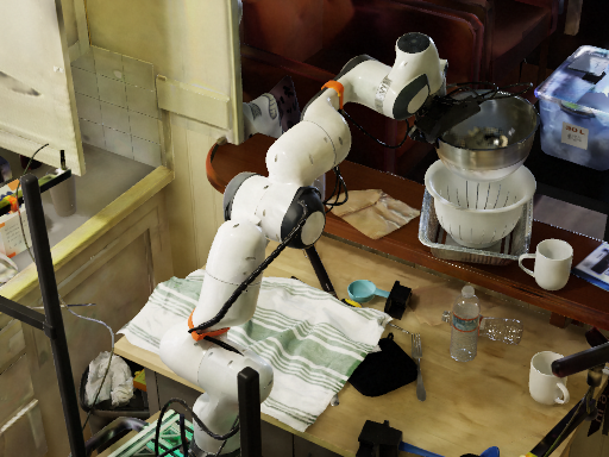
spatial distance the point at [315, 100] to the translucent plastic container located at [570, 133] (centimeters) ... 210
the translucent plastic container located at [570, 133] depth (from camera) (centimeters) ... 424
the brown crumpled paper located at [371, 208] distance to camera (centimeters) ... 299
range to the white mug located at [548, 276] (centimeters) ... 268
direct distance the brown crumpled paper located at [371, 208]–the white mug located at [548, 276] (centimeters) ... 53
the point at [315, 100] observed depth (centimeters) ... 236
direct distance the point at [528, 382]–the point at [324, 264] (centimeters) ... 65
